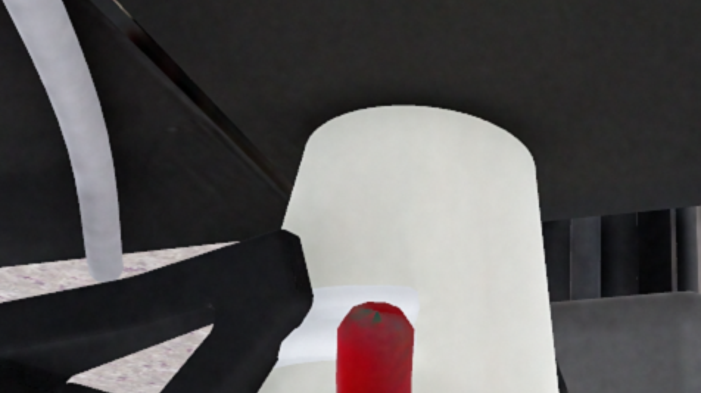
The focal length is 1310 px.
Input: How much farther from the camera is the spot at pixel x=589, y=280 than the spot at pixel x=298, y=299?
Output: 409 millimetres
Input: Depth of the spot at pixel x=435, y=128 from the viewer?
Output: 207 millimetres
Input: More than 80 millimetres between the camera and the spot at pixel x=265, y=334? Write 1 for yes and 0 for no.
Output: 1
Input: how far away is the spot at pixel x=67, y=343 from the camera in this shot
Output: 214 millimetres
Input: I want to know how far the spot at pixel x=370, y=146 is from the camera.
Output: 207 millimetres
